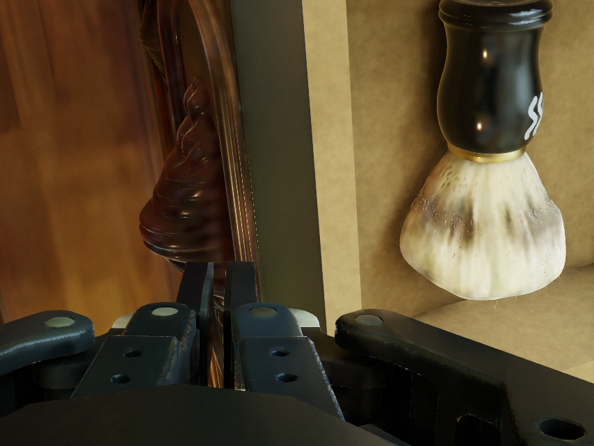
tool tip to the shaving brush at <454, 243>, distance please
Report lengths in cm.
11.9 centimetres

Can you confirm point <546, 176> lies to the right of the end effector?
yep

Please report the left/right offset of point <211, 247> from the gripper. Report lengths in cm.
left 0.4 centimetres

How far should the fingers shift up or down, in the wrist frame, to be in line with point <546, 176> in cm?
up 0.7 centimetres

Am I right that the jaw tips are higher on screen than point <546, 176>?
nope

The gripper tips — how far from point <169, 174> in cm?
6.6 centimetres

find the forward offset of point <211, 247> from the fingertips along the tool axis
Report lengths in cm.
5.5 centimetres

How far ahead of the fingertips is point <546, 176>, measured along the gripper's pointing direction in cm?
13.3 centimetres

